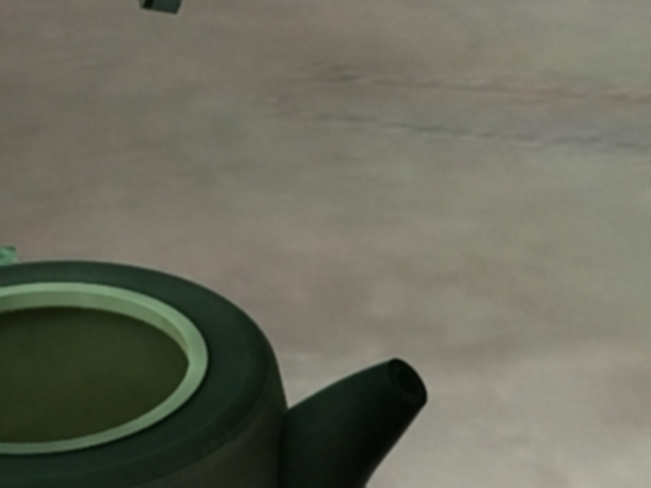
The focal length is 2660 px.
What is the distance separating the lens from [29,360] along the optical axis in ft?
1.736

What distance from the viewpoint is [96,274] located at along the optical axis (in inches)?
20.13

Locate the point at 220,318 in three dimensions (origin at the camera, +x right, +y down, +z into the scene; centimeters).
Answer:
(-2.0, 1.4, 49.6)

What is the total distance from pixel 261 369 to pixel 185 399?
0.017 m

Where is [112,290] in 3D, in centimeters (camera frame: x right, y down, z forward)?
(-4.0, 0.9, 50.4)

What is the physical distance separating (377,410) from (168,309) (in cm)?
5.0

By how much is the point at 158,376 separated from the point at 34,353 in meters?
0.025

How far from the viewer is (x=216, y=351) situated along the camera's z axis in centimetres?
48.5

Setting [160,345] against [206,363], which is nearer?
[206,363]

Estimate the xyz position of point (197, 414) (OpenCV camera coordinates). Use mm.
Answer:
(-22, 30, 466)

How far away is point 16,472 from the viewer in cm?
45.0

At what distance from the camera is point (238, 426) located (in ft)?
1.523

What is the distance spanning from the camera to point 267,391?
1.559ft

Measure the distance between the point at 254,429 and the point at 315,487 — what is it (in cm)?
1.7

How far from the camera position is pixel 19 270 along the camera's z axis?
0.513 metres

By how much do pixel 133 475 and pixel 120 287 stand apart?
0.065 metres

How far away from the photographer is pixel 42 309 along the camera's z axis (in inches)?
20.53

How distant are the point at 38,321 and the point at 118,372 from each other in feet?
0.065

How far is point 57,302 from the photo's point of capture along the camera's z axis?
0.506 meters
